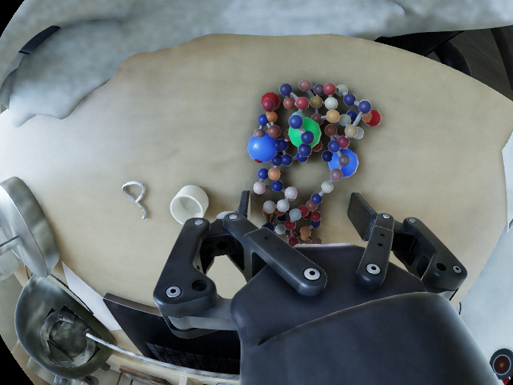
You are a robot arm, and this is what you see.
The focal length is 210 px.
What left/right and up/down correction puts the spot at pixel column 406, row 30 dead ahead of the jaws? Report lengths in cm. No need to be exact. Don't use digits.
right by twelve centimetres / up by seventeen centimetres
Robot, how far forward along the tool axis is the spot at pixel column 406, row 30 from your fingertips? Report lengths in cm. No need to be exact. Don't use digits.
four centimetres
